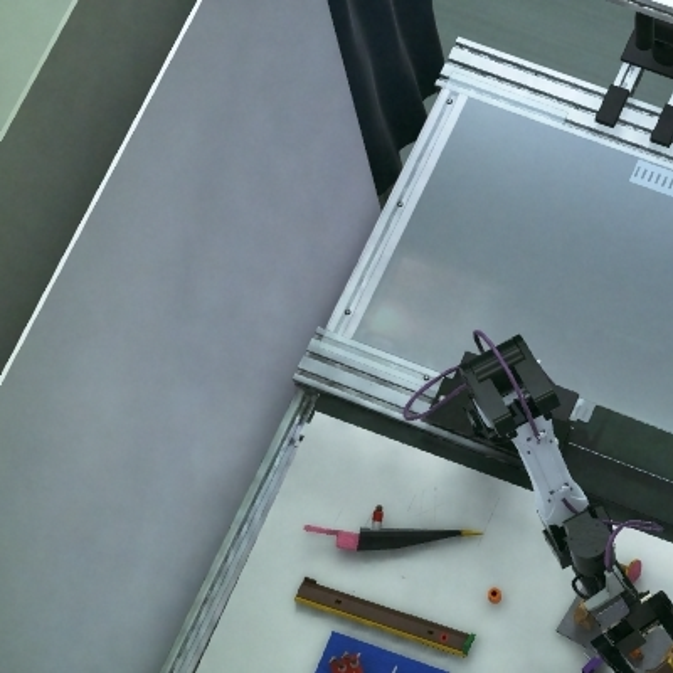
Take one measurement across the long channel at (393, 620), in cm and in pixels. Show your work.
Actual size: about 26.3 cm
Opposite edges: (299, 588), (470, 646)
Size in the image = sqrt((470 - 299)^2 + (646 - 588)^2) = 181 px
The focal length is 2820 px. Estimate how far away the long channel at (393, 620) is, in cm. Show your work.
Depth = focal length * actual size / size in the image = 2820 * 26.3 / 181 = 409.8 cm
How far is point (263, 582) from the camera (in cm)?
401.7
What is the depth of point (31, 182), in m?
3.306
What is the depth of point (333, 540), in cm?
403.5
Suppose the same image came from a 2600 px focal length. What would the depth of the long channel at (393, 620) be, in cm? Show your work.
Depth = focal length * actual size / size in the image = 2600 * 26.3 / 181 = 377.8 cm
